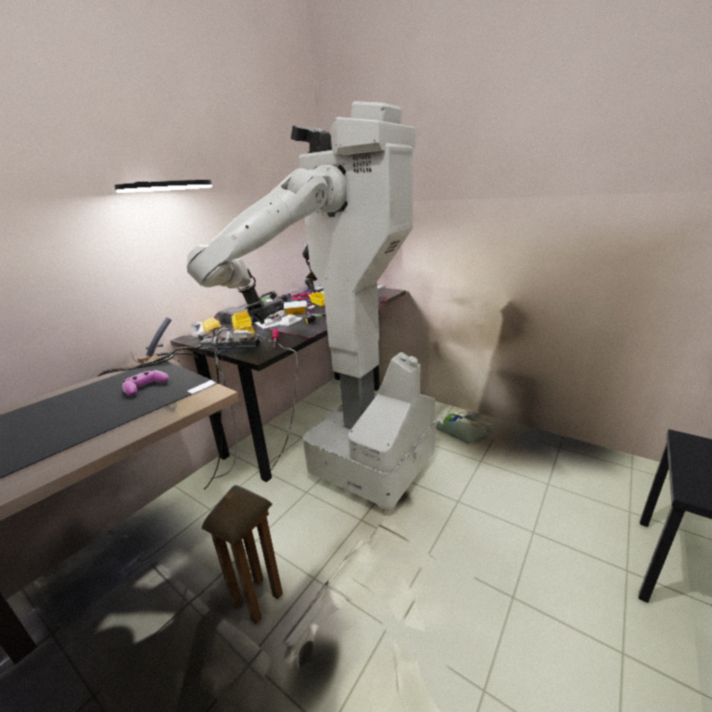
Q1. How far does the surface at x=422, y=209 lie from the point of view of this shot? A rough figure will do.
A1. 2.1m

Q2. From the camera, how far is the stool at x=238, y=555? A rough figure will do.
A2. 1.1m

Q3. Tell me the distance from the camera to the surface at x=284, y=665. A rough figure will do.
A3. 1.2m

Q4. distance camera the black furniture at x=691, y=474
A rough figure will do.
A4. 1.2m

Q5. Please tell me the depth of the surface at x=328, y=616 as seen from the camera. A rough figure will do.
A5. 1.3m

